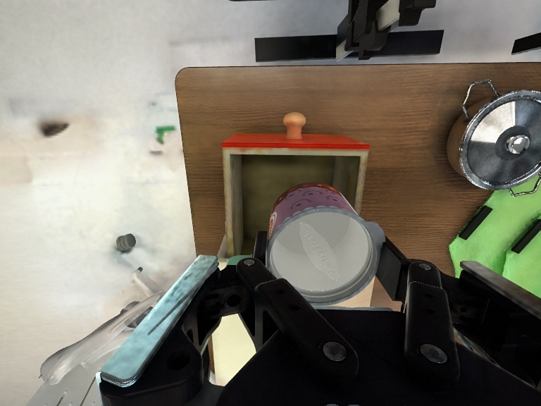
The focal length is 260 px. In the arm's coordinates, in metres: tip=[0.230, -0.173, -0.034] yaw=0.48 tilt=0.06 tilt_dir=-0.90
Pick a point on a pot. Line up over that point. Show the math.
Pot: at (458, 134)
Where the gripper would land: (310, 221)
Offset right in the picture ~ 0.166 m
Offset up in the picture ~ 0.058 m
Picture right, in the arm's axes = (cos(yaw), sin(yaw)) = (cos(0.48), sin(0.48)) = (0.887, 0.462)
Picture up, in the arm's axes = (-sin(yaw), cos(yaw)) = (-0.462, 0.887)
Move = offset right * picture right + offset up * picture up = 0.166 * (0.887, 0.462) + 0.058 * (-0.462, 0.887) = (0.120, 0.128) m
Target = tip + move = (0.230, -0.173) + (0.120, 0.128) = (0.350, -0.045) m
Distance to move = sqrt(0.120**2 + 0.128**2) = 0.175 m
Already lined up (within 0.02 m)? 0.175 >= 0.02, so no
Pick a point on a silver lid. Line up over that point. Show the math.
Silver lid: at (504, 157)
Where the gripper would land: (310, 221)
Offset right in the picture ~ 0.208 m
Offset up in the picture ~ 0.037 m
Picture right, in the arm's axes = (cos(yaw), sin(yaw)) = (cos(0.48), sin(0.48)) = (0.887, 0.462)
Picture up, in the arm's axes = (-sin(yaw), cos(yaw)) = (-0.462, 0.887)
Move = offset right * picture right + offset up * picture up = 0.208 * (0.887, 0.462) + 0.037 * (-0.462, 0.887) = (0.167, 0.129) m
Target = tip + move = (0.230, -0.173) + (0.167, 0.129) = (0.397, -0.044) m
Distance to move = sqrt(0.167**2 + 0.129**2) = 0.211 m
Already lined up (within 0.02 m)? 0.211 >= 0.02, so no
